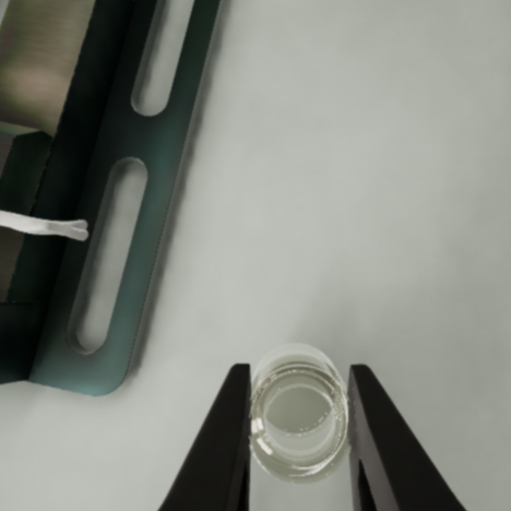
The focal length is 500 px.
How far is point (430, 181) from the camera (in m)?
0.159
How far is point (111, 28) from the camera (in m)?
0.151
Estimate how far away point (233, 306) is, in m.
0.151
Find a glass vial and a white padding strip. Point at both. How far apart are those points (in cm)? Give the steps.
Glass vial: at (282, 415), depth ~ 11.6 cm
White padding strip: at (25, 223), depth ~ 10.7 cm
Gap in the image plane ~ 7.2 cm
Depth gap = 11.6 - 10.7 = 0.9 cm
Distance = sqrt(gap in the image plane**2 + depth gap**2) = sqrt(7.2**2 + 0.9**2) = 7.3 cm
